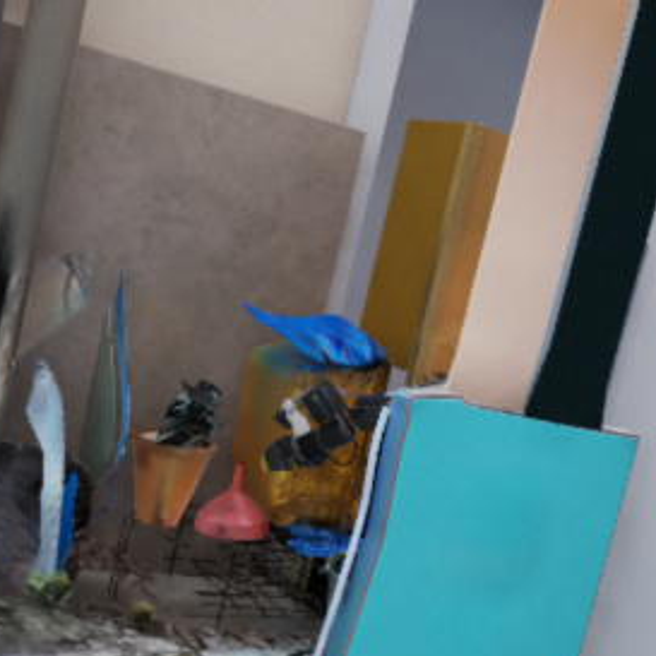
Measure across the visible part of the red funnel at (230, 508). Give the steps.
Physical span ≈ 12.7 cm
Edge pixels: (195, 523), (252, 499)
Apparent span = sqrt((252 - 195)^2 + (523 - 499)^2) = 62 px
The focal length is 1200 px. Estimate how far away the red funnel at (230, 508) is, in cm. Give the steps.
Depth = focal length * physical span / apparent span = 1200 * 12.7 / 62 = 245.8 cm
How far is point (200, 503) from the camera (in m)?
2.772
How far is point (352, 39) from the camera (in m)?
2.710
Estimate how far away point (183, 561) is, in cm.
278.7
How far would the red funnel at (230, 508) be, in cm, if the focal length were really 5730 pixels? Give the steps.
Depth = focal length * physical span / apparent span = 5730 * 12.7 / 62 = 1173.7 cm
